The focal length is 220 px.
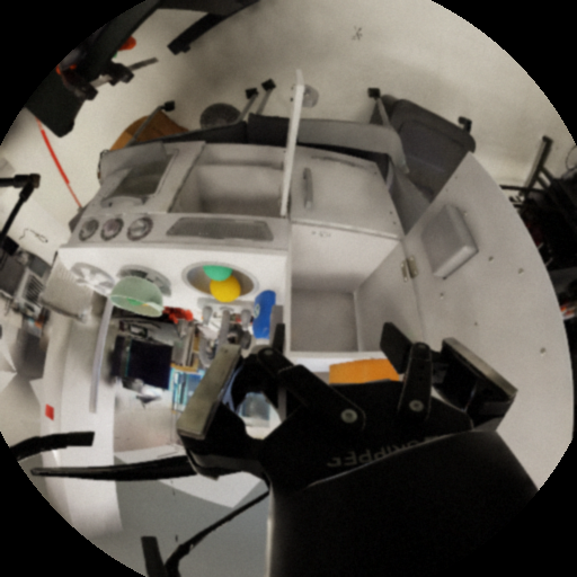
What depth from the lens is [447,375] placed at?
0.320 ft

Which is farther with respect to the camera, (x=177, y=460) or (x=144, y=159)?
(x=144, y=159)

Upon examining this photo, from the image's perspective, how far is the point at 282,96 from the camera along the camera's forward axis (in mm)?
728

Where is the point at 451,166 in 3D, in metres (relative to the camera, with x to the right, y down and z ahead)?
(0.710, -0.533, 0.678)

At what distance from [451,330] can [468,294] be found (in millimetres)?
63

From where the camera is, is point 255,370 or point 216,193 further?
point 216,193

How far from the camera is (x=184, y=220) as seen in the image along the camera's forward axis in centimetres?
36.2

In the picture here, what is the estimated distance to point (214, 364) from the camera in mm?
90

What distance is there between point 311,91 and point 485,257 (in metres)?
0.351

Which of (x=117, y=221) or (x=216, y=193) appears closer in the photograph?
(x=117, y=221)

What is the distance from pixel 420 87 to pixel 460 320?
1067mm

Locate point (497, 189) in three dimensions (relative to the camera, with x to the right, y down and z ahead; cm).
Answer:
(27.3, -12.9, 17.6)

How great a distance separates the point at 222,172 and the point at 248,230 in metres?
0.237

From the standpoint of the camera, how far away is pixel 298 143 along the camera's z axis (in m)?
0.549

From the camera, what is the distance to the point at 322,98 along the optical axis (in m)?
0.728

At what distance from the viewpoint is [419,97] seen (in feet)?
2.046

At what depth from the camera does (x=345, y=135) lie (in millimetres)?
354
